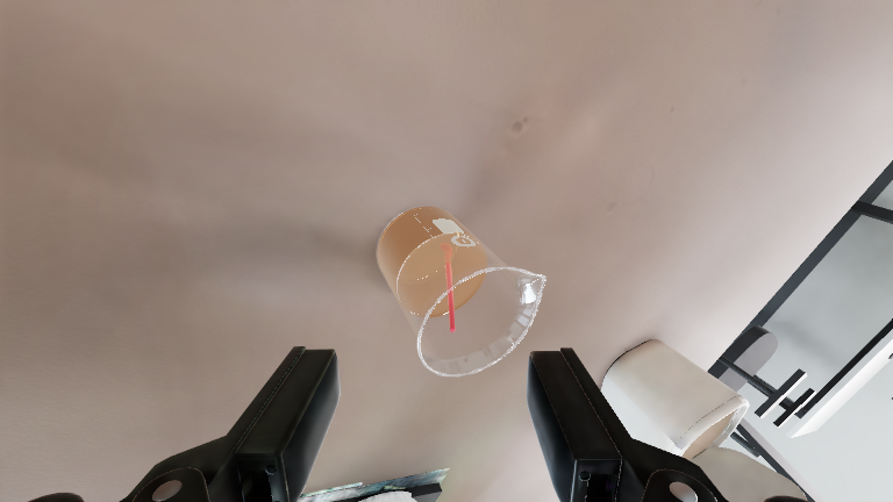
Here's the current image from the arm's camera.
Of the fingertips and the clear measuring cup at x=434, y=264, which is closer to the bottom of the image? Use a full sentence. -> The fingertips are closer to the bottom edge than the clear measuring cup at x=434, y=264.
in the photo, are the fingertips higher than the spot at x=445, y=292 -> No.
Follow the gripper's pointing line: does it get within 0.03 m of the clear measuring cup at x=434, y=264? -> yes
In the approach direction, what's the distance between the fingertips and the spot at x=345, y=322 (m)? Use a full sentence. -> Counting only the direction the gripper points, the spot at x=345, y=322 is ahead of the jaw tips by 0.139 m.
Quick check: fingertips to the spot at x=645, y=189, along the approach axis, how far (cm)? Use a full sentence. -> The axial distance from the jaws to the spot at x=645, y=189 is 24.9 cm.
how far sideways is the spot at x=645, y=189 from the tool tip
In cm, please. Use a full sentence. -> Relative to the jaws, the side-to-side position of the spot at x=645, y=189 is 20.8 cm right.
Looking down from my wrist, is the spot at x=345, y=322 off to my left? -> yes
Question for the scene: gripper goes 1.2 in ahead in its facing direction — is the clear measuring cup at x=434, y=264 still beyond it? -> yes
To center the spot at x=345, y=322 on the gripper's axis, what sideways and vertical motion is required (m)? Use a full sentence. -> The in-plane displacement from the gripper axis to the spot at x=345, y=322 amounts to 0.075 m left and 0.056 m down.
